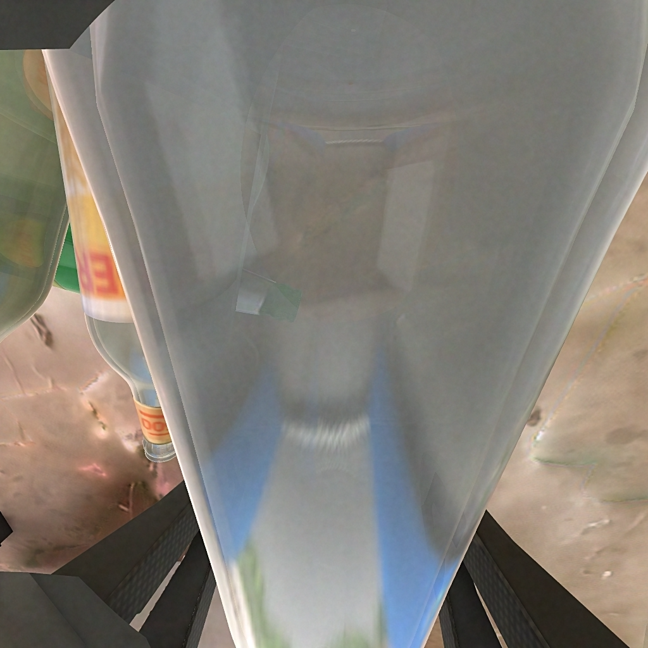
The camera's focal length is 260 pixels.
The distance between the camera and pixel (228, 631) comes out to 28.1 centimetres.
The Euclidean distance from pixel (180, 624) to pixel (452, 597) measures 7.2 centimetres.
The distance from pixel (26, 591) to pixel (228, 631) is 43.5 centimetres.
Pixel (76, 232) is at a depth of 9.8 centimetres.
The z-distance from the camera to pixel (180, 624) is 6.6 centimetres.
Pixel (452, 597) has a depth from the camera of 6.9 centimetres.
The camera sees pixel (26, 591) at a depth of 1.0 centimetres.
